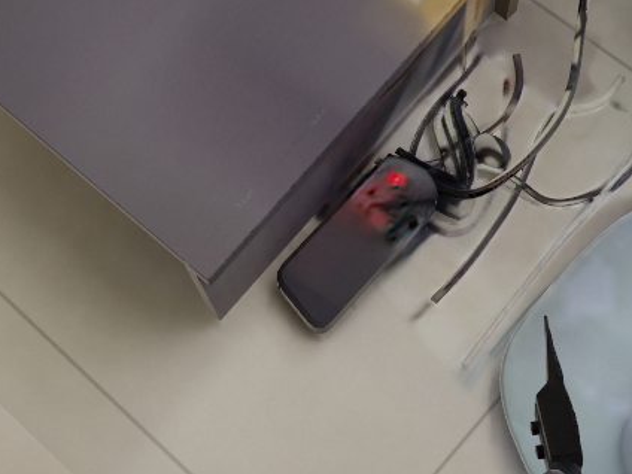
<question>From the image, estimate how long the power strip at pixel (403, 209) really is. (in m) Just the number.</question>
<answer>0.19</answer>
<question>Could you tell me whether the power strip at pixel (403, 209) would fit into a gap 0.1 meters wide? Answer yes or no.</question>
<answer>Yes</answer>
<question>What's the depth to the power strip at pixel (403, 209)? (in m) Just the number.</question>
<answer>1.25</answer>
